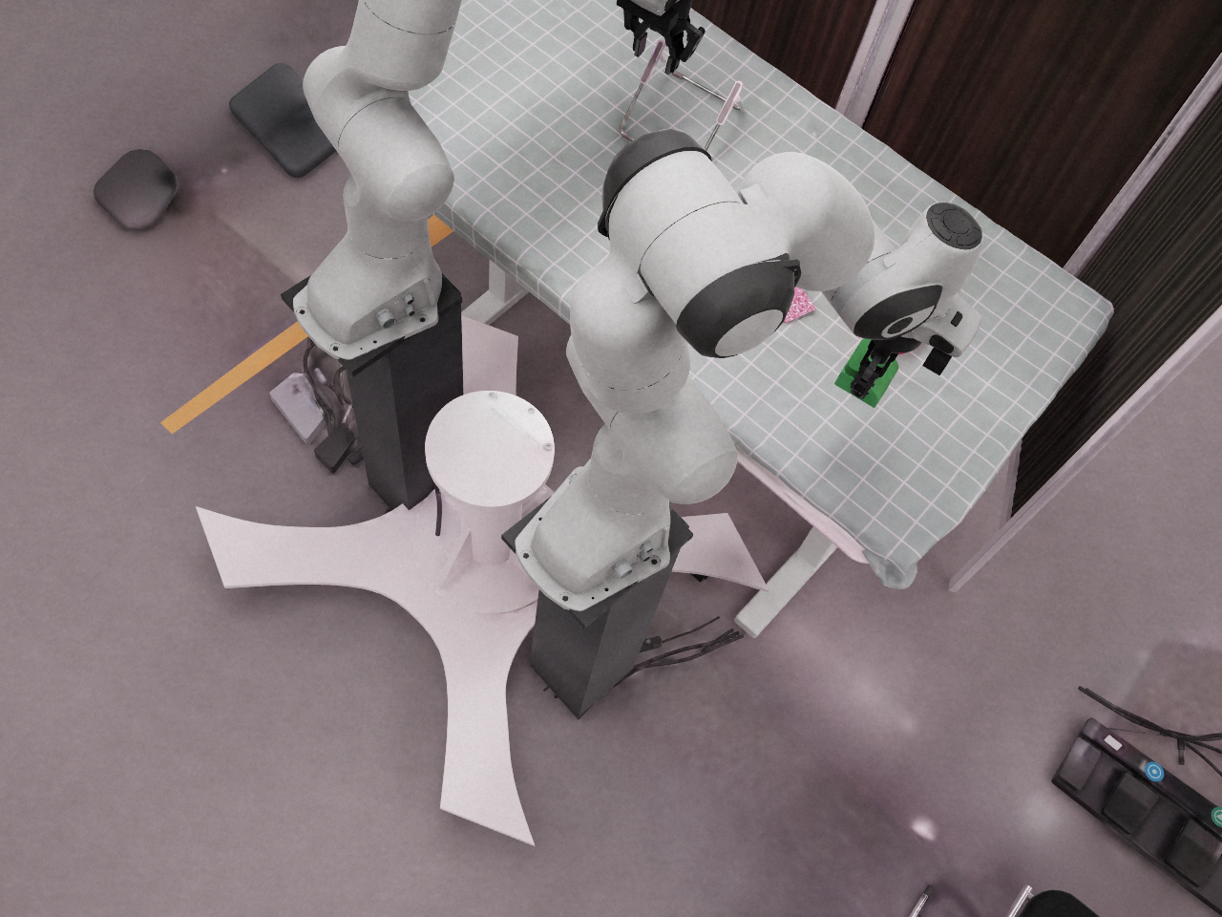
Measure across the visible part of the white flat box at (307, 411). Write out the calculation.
Physical size ≈ 13.3 cm
Edges: (283, 380), (321, 429)
Size in the image = sqrt((321 - 283)^2 + (429 - 380)^2) = 62 px
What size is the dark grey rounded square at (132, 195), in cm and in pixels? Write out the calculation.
Physical size ≈ 17.6 cm
Edges: (111, 216), (165, 163)
Size in the image = sqrt((165 - 111)^2 + (216 - 163)^2) = 76 px
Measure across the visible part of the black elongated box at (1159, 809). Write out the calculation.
Physical size ≈ 16.4 cm
Edges: (1132, 847), (1181, 780)
Size in the image = sqrt((1181 - 1132)^2 + (847 - 780)^2) = 83 px
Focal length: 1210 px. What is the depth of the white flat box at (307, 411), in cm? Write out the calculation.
Depth = focal length * physical size / size in the image = 1210 * 13.3 / 62 = 259.6 cm
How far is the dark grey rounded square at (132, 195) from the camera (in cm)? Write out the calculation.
Depth = focal length * physical size / size in the image = 1210 * 17.6 / 76 = 280.2 cm
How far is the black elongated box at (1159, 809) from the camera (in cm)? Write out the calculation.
Depth = focal length * physical size / size in the image = 1210 * 16.4 / 83 = 239.1 cm
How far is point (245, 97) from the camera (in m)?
2.83
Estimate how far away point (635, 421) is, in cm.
133.4
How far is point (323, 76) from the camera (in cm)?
148.0
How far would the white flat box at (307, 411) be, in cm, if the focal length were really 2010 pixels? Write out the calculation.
Depth = focal length * physical size / size in the image = 2010 * 13.3 / 62 = 431.2 cm
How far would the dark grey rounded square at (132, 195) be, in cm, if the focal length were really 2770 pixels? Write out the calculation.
Depth = focal length * physical size / size in the image = 2770 * 17.6 / 76 = 641.5 cm
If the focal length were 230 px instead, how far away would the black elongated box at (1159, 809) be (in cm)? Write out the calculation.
Depth = focal length * physical size / size in the image = 230 * 16.4 / 83 = 45.4 cm
